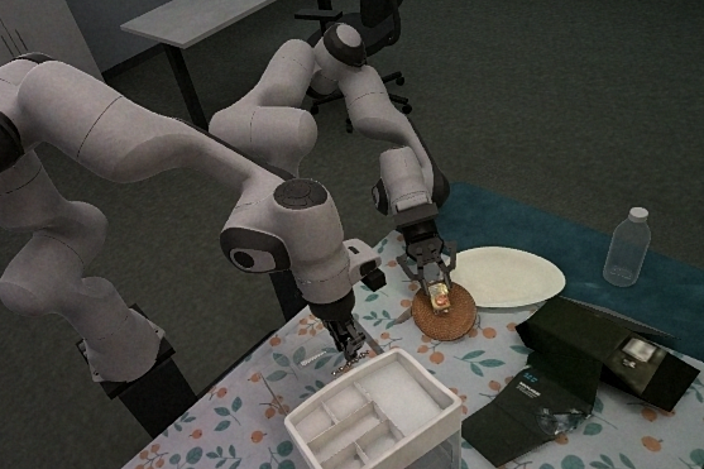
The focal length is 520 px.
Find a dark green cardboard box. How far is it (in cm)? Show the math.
Pixel: (573, 340)
Edges: (547, 301), (585, 419)
Apparent size = √((585 − 547)² + (419 − 301)²) = 124 px
True size ≈ 21.5 cm
Distance from the camera = focal length × true size / apparent size = 520 × 21.5 / 124 = 90.2 cm
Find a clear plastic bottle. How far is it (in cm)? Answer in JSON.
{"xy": [632, 252], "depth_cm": 102.8}
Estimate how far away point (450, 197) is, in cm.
141.3
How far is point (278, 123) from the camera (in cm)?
110.2
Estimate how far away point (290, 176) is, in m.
0.810
